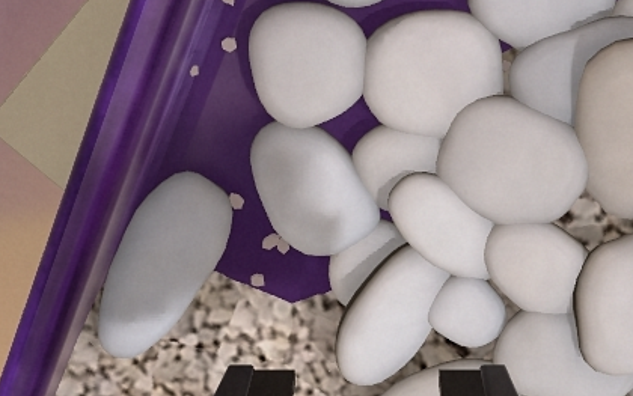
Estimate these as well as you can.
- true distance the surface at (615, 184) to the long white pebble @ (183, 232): 3.9 inches.
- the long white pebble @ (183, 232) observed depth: 9.8 inches.
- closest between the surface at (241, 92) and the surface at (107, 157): The surface at (107, 157).
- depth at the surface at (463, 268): 9.6 inches.
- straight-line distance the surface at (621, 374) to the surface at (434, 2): 3.7 inches.
